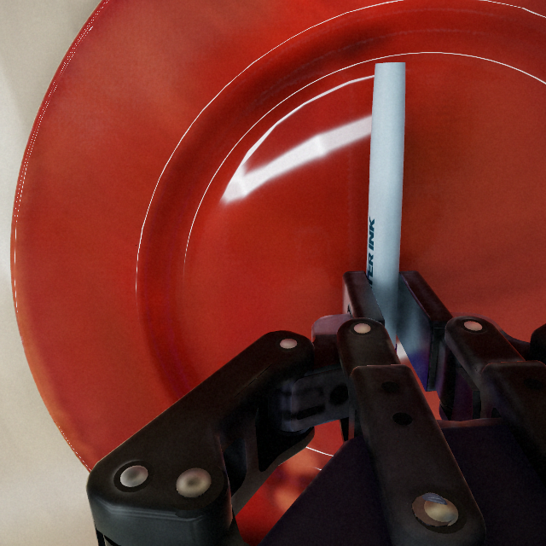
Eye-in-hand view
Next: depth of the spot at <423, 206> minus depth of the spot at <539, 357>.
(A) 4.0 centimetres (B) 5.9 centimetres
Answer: (B)
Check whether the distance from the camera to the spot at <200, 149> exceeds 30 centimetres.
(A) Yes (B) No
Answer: (B)
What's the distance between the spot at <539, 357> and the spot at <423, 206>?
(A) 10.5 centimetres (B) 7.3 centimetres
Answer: (B)
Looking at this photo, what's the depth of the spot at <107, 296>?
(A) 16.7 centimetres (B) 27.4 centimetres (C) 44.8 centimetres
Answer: (A)
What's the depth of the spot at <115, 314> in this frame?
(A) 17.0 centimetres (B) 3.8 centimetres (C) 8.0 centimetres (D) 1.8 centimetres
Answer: (A)
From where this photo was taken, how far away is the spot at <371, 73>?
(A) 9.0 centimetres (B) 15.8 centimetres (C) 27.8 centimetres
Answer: (B)
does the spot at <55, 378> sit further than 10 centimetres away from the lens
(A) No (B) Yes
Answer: (B)
